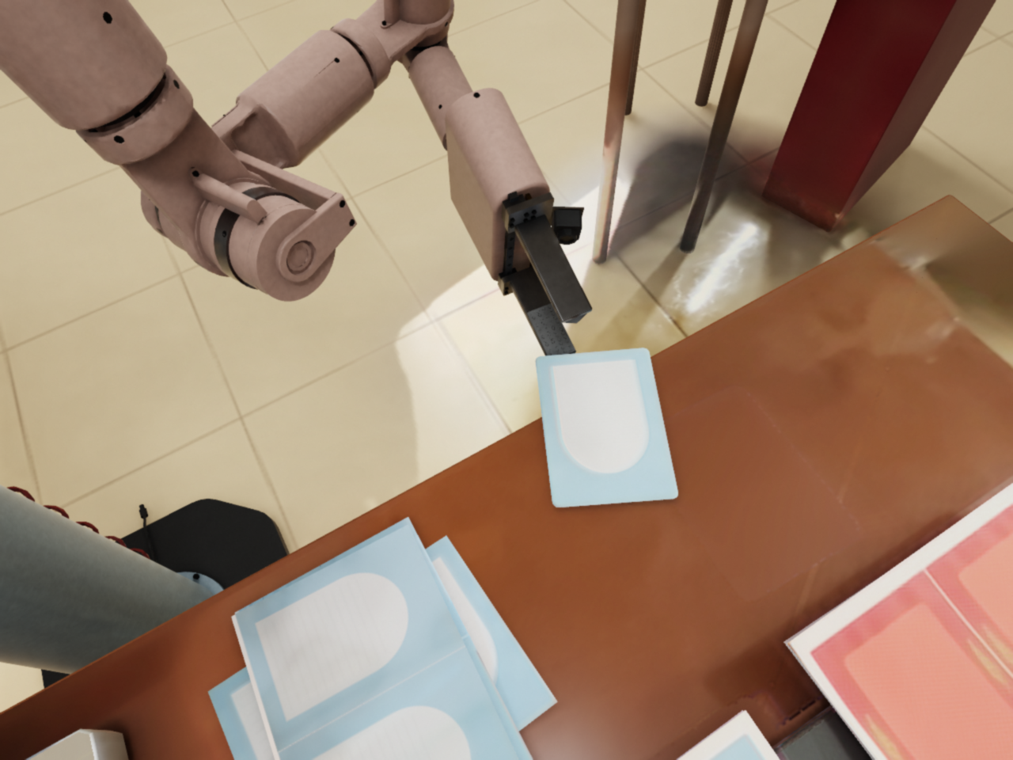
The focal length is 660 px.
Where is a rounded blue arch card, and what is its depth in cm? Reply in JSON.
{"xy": [624, 440], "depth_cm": 53.1}
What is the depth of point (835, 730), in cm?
40.6
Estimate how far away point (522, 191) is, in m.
0.501
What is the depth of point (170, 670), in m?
0.464
